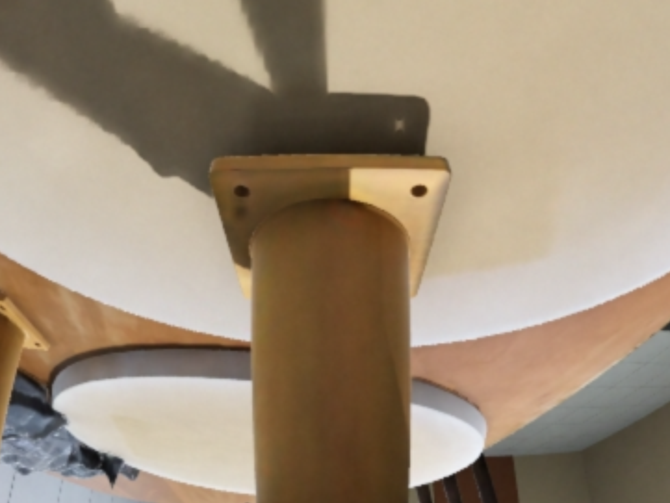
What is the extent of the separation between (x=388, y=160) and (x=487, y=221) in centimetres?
5.5

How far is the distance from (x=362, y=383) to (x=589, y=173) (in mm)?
99

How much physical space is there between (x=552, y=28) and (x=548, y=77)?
0.014 m

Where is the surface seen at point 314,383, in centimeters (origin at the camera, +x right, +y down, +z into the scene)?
(-0.5, 3.0, 9.6)

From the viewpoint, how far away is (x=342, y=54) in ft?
0.326

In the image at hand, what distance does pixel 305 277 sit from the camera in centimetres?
10.6

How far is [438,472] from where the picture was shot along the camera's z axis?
424mm

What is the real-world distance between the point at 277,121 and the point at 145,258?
0.082 metres

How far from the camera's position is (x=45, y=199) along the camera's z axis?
133 mm

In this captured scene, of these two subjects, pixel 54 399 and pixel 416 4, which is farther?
pixel 54 399

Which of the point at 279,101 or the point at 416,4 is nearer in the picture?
the point at 416,4

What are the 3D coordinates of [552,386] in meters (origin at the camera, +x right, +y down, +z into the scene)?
(0.167, 0.103, 0.293)

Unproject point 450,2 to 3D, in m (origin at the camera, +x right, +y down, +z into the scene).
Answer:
(0.027, -0.058, 0.088)

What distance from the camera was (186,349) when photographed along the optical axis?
0.792ft

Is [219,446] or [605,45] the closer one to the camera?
[605,45]

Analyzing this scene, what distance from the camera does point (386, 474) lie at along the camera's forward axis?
93mm

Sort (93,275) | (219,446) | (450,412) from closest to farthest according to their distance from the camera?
1. (93,275)
2. (450,412)
3. (219,446)

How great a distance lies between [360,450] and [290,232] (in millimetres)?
56

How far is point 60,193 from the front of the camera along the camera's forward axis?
132 mm

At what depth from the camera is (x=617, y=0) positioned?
0.081m

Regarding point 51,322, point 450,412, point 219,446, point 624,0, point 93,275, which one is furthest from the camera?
point 219,446

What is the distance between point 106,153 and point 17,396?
0.296 m

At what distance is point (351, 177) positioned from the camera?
0.106 m
